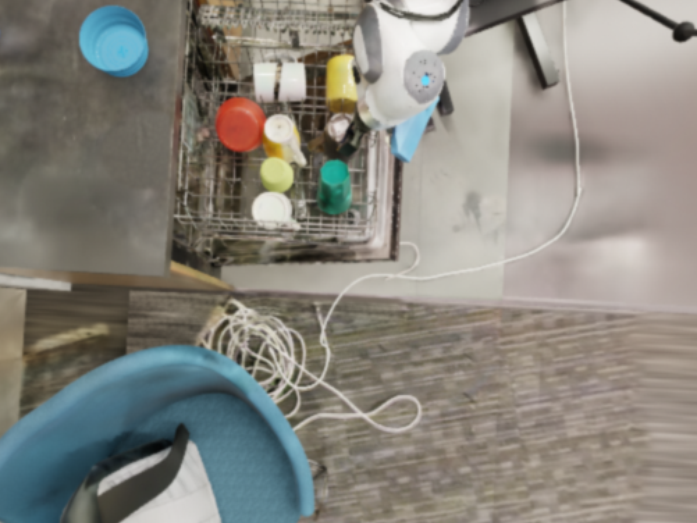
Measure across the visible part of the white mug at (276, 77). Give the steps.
Physical size ≈ 11.5 cm
Edges: (253, 77), (304, 77)
Apparent size = 304 - 253 = 51 px
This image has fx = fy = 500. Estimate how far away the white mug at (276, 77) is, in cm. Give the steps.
Depth = focal length × physical size / apparent size = 500 × 11.5 / 51 = 112.7 cm
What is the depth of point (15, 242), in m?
0.937
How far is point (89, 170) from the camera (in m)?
0.940
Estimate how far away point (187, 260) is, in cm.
135.4
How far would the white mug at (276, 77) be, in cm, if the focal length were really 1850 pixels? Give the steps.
Depth = focal length × physical size / apparent size = 1850 × 11.5 / 51 = 417.2 cm
